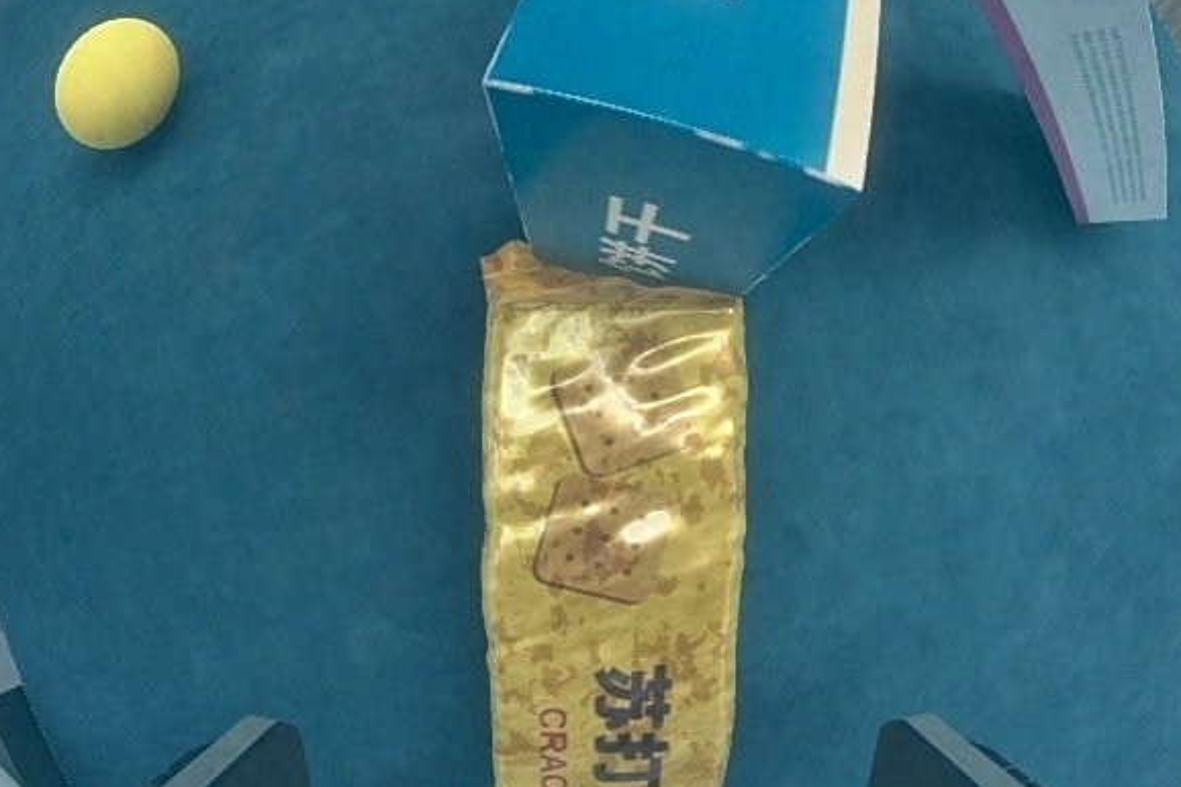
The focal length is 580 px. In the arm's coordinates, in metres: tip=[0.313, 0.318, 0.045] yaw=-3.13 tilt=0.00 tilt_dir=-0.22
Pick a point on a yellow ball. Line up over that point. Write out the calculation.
Yellow ball: at (97, 107)
Where the gripper would land: (589, 673)
Offset right in the image ≈ -0.157 m
Offset up in the image ≈ 0.155 m
Image right, in the arm's axes = (cos(yaw), sin(yaw)) = (cos(-3.13), sin(-3.13)) = (-1.000, -0.012)
Image up, in the arm's axes = (-sin(yaw), cos(yaw)) = (0.012, -1.000)
Move = offset right × image right + offset up × image up = -0.157 × (-1.000, -0.012) + 0.155 × (0.012, -1.000) = (0.159, -0.153) m
Target = tip + move = (0.313, 0.318) + (0.159, -0.153) = (0.472, 0.165) m
Distance to move = √(0.159² + (-0.153)²) = 0.221 m
Lined up already (within 0.02 m)? 0.221 ≥ 0.02, so no
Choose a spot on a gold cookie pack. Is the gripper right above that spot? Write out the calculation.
Gold cookie pack: at (624, 409)
Where the gripper would land: (589, 673)
Offset right in the image ≈ 0.008 m
Offset up in the image ≈ 0.056 m
Image right, in the arm's axes = (cos(yaw), sin(yaw)) = (cos(-3.13), sin(-3.13)) = (-1.000, -0.012)
Image up, in the arm's axes = (-sin(yaw), cos(yaw)) = (0.012, -1.000)
Move = offset right × image right + offset up × image up = 0.008 × (-1.000, -0.012) + 0.056 × (0.012, -1.000) = (-0.007, -0.056) m
Target = tip + move = (0.313, 0.318) + (-0.007, -0.056) = (0.306, 0.262) m
Distance to move = √((-0.007)² + (-0.056)²) = 0.056 m
Lined up (within 0.02 m)? 0.056 ≥ 0.02, so no
